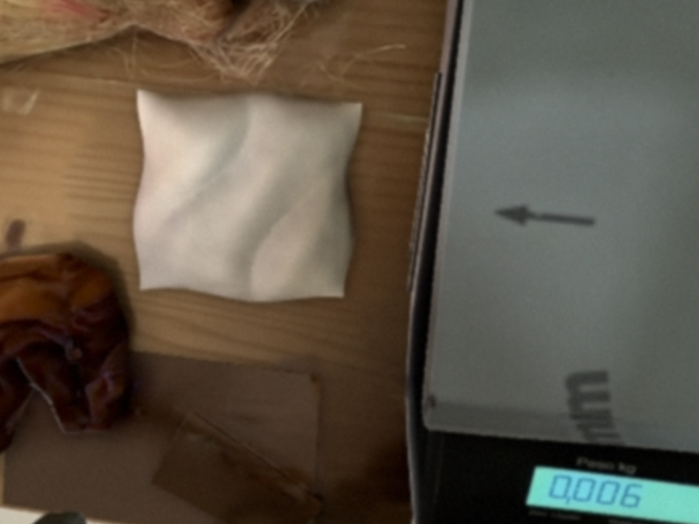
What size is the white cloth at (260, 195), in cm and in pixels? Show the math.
Actual span ≈ 13.9 cm
Opposite edges: (138, 192), (351, 198)
Apparent span = sqrt((351 - 138)^2 + (198 - 192)^2) = 213 px
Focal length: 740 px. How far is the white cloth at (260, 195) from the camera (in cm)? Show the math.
Distance = focal length * actual span / apparent span = 740 * 13.9 / 213 = 48.3 cm
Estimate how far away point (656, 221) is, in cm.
27.6
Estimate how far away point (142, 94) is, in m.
0.480
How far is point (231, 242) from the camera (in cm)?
47.9
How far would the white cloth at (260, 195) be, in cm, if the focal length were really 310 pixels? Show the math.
Distance = focal length * actual span / apparent span = 310 * 13.9 / 213 = 20.2 cm
